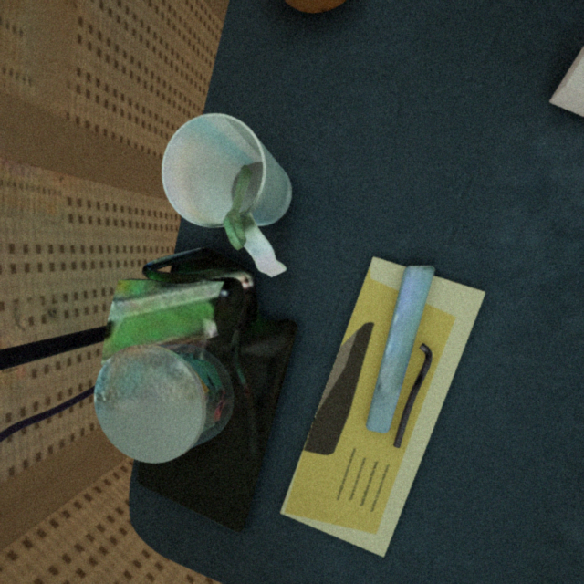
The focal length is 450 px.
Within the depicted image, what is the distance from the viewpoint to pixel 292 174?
0.401 metres

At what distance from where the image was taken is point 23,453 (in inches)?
20.40

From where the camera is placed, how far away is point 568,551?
37.2cm

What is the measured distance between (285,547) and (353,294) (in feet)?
0.832

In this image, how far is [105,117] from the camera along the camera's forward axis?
0.647m

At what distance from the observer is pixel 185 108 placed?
0.863 meters

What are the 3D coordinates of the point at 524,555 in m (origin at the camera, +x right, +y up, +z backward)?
(0.196, -0.222, -0.380)

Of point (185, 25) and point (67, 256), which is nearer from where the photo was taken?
point (67, 256)

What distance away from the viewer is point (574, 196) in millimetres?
348

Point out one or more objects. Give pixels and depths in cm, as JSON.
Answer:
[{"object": "translucent container", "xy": [187, 182], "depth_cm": 34.4}, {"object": "light blue bar", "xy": [404, 327], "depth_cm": 37.4}, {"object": "green strip", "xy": [234, 222], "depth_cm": 29.1}, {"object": "dark bent rod", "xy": [428, 354], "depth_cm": 37.5}]

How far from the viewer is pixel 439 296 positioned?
37.5 cm

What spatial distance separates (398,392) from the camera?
381 millimetres

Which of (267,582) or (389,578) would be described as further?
(267,582)

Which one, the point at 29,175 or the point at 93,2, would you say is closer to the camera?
the point at 29,175

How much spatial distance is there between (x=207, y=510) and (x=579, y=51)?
0.504 meters

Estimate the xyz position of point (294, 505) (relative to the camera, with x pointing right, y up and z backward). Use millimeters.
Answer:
(2, -201, -423)

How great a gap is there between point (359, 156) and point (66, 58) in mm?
424

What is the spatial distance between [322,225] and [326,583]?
33.5cm
